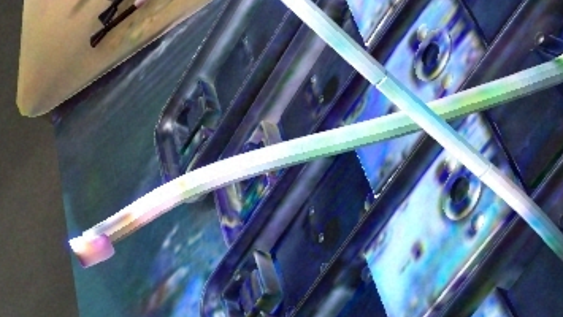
How far off is the thin sticks at pixel (102, 16) from whoever took this picture in cm? A rough figure will do. -> approx. 96 cm
Give me the range from the camera to the surface at (300, 83). [cm] A rough figure will do. -> approx. 74 cm
how much farther is the surface at (224, 62) compared to the surface at (181, 186)
[cm] A rough figure will do. -> approx. 32 cm
